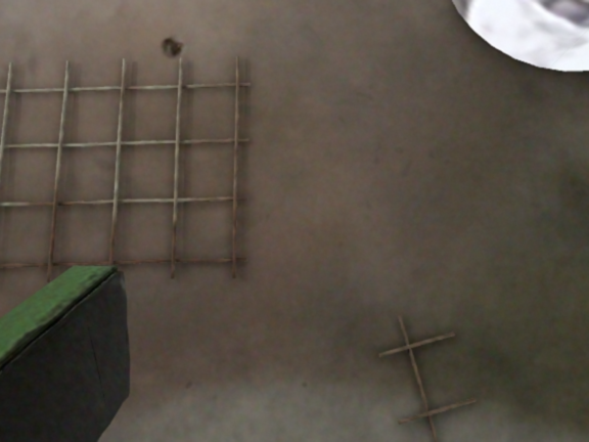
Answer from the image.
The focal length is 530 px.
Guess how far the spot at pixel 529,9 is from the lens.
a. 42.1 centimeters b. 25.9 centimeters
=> a.
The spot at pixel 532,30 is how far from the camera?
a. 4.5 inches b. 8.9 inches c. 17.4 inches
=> c.
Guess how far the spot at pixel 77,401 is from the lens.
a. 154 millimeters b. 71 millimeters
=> b.
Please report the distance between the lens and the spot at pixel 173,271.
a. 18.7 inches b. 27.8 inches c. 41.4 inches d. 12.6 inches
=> a.
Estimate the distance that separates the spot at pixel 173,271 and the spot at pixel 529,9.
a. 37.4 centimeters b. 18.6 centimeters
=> a.
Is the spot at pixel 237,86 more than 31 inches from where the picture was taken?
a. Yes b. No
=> b.
